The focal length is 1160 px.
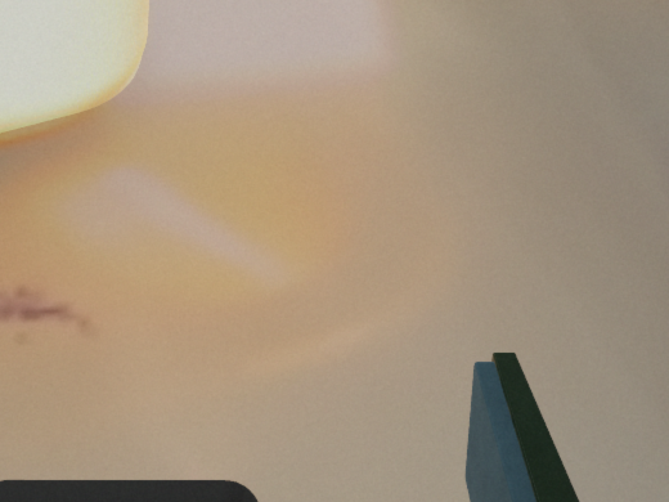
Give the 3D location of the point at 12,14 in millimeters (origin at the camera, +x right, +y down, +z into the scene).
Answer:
(-101, -74, 361)

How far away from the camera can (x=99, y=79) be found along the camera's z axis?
15.77 inches

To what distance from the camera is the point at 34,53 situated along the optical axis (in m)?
0.377

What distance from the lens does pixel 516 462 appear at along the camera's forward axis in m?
0.157

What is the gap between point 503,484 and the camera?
15.6 cm

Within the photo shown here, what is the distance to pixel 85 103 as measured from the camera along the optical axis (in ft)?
1.338

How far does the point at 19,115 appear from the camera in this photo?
0.397 meters

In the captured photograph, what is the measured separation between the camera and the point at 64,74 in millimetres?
390

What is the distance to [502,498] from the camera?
0.513ft

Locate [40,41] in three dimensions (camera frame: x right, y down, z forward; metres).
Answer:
(-0.096, -0.068, 0.374)

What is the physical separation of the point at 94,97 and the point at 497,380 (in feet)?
0.876

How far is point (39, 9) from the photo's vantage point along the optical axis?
364 mm

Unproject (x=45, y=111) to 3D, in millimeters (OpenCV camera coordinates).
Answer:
(-101, -49, 401)
